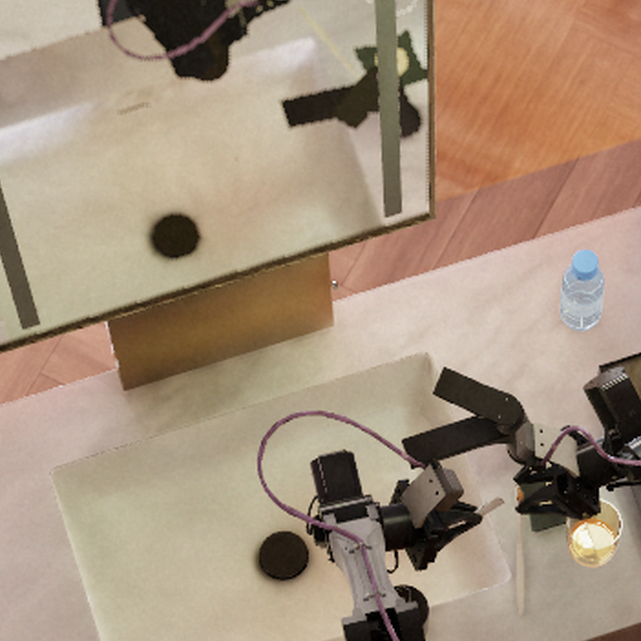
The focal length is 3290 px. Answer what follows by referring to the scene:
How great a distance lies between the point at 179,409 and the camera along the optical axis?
14.554 ft

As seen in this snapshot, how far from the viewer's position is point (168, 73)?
3.71m

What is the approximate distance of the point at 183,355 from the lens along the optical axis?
4403 millimetres

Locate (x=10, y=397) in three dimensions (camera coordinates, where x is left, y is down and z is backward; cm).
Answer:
(50.0, 12.3, -532.0)

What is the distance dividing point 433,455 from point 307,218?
359 mm

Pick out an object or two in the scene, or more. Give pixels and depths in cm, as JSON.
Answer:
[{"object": "black faucet lever", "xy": [470, 395], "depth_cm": 424.6}, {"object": "vanity mirror", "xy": [258, 101], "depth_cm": 383.5}]

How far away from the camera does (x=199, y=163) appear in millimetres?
3930

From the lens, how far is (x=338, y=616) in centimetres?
444.5

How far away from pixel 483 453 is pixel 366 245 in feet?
3.49

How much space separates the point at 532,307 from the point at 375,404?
25.6cm

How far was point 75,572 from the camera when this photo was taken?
4350mm

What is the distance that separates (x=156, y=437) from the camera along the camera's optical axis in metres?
4.43

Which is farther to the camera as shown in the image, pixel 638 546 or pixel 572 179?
pixel 572 179

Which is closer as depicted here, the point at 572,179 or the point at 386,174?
the point at 386,174

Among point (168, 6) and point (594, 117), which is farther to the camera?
point (594, 117)

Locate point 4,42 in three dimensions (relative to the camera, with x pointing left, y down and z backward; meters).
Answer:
(0.338, -0.297, -3.531)

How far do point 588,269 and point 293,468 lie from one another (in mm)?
525

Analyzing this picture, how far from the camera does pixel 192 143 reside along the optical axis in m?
3.88
